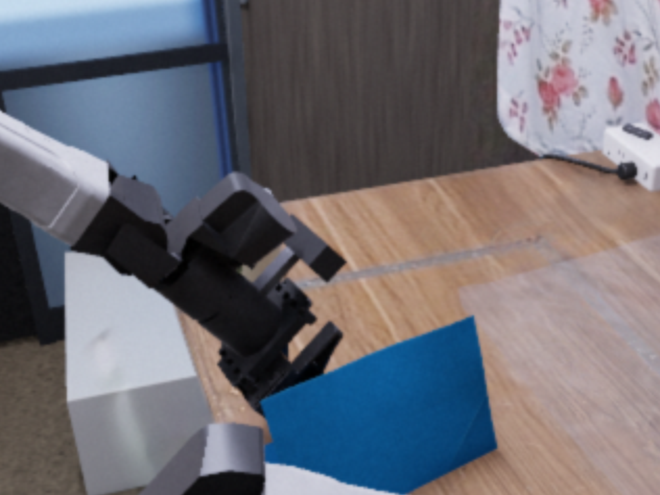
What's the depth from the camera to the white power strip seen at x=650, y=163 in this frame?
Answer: 4.8 ft
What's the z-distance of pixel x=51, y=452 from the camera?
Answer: 7.8 ft
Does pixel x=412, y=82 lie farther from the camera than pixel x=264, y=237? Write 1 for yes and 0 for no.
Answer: 1
